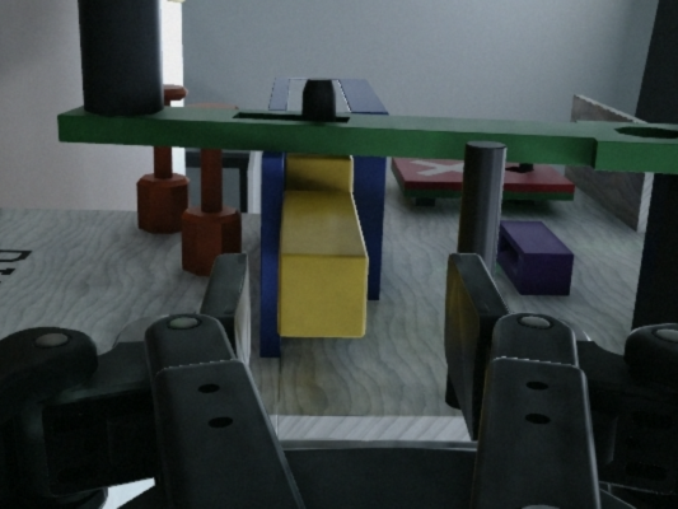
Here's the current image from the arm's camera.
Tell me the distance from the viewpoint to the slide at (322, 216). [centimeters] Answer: Approx. 22.3cm
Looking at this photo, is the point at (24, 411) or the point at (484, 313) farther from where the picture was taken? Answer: The point at (484, 313)
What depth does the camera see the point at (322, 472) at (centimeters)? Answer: Approx. 9.5cm
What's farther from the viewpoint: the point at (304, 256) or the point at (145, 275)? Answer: The point at (145, 275)
